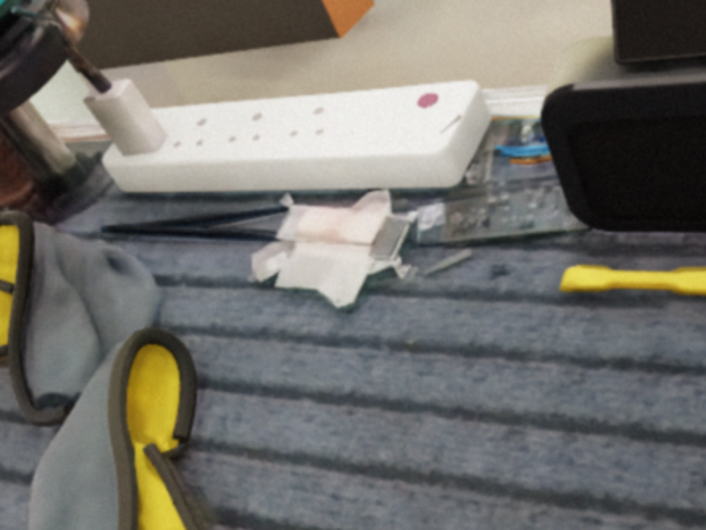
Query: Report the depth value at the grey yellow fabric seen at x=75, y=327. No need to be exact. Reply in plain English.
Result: The picture puts the grey yellow fabric seen at x=75, y=327 at a depth of 54 cm.
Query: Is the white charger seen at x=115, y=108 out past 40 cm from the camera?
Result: yes
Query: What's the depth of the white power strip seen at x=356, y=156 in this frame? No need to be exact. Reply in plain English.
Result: The camera's distance to the white power strip seen at x=356, y=156 comes out to 55 cm.
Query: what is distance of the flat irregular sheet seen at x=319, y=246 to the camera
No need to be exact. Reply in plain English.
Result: The range from the camera to the flat irregular sheet seen at x=319, y=246 is 54 cm.
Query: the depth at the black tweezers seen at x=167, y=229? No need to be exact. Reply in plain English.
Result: The z-distance from the camera to the black tweezers seen at x=167, y=229 is 61 cm.
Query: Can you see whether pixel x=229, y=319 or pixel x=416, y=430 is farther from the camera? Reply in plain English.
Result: Comparing how far pixel x=229, y=319 and pixel x=416, y=430 are from the camera, the farther is pixel x=229, y=319.
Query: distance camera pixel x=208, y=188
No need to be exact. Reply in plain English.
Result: The distance from the camera to pixel x=208, y=188 is 63 cm.
